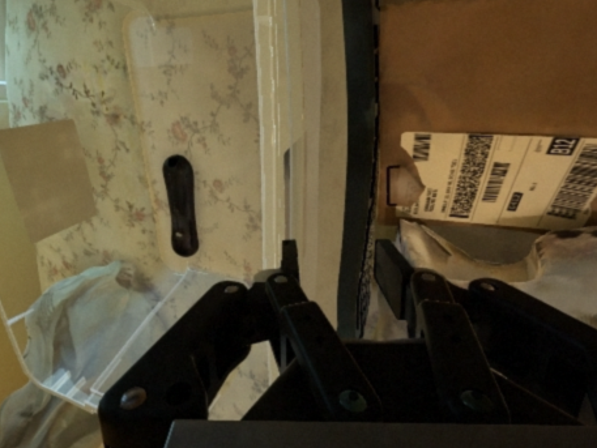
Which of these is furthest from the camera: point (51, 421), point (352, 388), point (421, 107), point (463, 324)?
point (51, 421)

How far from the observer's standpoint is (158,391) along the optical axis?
0.075 meters

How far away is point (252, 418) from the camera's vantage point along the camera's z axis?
0.074 metres

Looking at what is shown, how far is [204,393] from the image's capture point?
7.6 centimetres

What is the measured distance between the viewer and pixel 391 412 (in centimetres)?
7.7

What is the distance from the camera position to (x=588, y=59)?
0.212 meters

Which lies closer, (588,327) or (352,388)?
(352,388)

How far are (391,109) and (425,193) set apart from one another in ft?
0.323

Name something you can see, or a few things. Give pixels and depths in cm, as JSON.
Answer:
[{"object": "long black slab", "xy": [361, 20], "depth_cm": 21.8}]

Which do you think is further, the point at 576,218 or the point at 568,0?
the point at 576,218

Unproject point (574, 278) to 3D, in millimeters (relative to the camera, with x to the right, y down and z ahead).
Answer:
(195, 37, 253)

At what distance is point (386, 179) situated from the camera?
1.046ft

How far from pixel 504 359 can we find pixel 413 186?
0.718 feet

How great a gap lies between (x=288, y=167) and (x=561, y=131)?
20.6 cm

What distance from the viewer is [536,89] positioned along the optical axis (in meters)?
0.234

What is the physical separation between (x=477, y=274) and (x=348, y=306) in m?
0.130

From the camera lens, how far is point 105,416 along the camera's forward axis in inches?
2.76

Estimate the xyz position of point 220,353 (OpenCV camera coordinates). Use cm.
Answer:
(-2.9, 4.5, 11.9)
